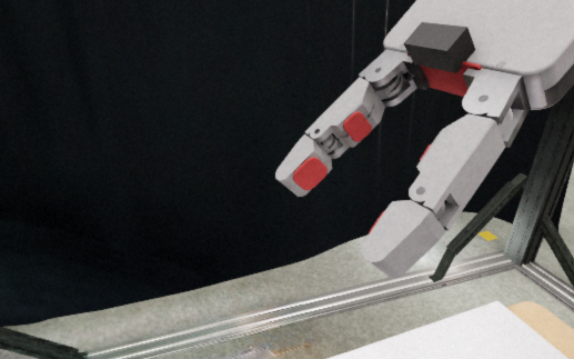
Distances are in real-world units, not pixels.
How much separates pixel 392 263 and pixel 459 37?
16.5 cm

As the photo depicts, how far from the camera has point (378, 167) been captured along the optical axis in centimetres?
165.7

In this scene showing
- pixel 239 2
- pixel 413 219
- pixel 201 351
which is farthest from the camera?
pixel 201 351

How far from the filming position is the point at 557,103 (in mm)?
1280

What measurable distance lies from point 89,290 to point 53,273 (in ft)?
0.458

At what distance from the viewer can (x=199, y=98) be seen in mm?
1175

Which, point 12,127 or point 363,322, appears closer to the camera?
point 12,127

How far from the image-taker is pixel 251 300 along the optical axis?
1.386 m

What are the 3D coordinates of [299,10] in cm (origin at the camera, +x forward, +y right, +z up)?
(120.4, 3.7, 57.7)

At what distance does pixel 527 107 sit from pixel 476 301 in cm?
134.7

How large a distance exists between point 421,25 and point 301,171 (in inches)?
6.06

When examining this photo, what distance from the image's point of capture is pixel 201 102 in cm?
118.2

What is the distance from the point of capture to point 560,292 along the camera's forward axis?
1.415 m

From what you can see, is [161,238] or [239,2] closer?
[239,2]

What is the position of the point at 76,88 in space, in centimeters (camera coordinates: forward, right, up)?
(104.6, -65.7, 28.3)

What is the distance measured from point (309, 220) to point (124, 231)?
747 millimetres

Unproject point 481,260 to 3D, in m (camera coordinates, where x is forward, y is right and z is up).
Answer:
(1.566, 0.803, -0.337)

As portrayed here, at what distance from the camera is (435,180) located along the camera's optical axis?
243mm

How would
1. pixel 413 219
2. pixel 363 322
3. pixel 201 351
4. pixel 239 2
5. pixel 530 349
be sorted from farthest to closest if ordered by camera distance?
pixel 363 322 > pixel 201 351 > pixel 239 2 > pixel 530 349 > pixel 413 219

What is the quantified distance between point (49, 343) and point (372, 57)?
4.742 feet

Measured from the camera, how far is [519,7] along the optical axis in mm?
270

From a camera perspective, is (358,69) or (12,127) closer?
(12,127)

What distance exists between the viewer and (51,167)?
1.100 metres
